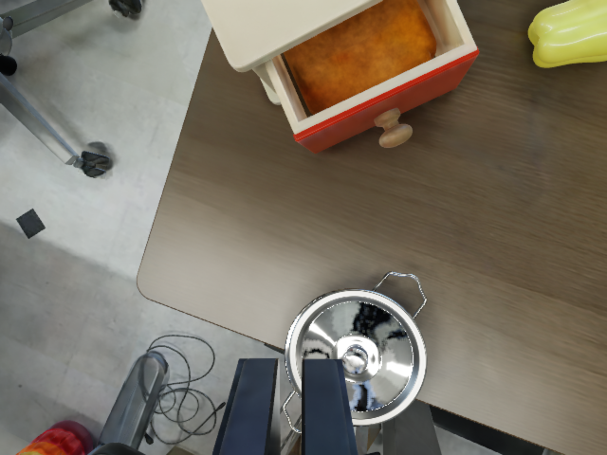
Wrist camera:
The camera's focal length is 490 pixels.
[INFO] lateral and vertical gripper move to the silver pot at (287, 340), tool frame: 0.9 cm left, 9.8 cm down
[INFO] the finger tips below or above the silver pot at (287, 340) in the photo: Below
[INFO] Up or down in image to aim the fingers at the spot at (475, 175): Up
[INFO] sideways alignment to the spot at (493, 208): 14.3 cm right
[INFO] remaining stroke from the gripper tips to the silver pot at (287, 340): 25.6 cm
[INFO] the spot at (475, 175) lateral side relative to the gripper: Right
